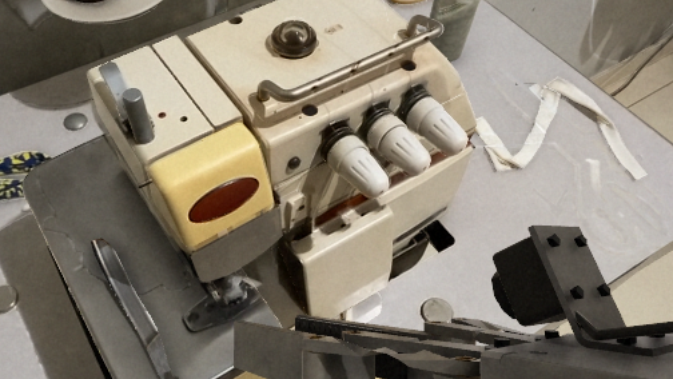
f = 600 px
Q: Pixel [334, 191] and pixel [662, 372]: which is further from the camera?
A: Pixel [334, 191]
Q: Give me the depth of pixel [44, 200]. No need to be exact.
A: About 41 cm
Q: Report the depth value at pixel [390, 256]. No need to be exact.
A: About 46 cm
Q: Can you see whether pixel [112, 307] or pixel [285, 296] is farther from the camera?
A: Pixel [285, 296]
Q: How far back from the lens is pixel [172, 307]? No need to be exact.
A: About 37 cm
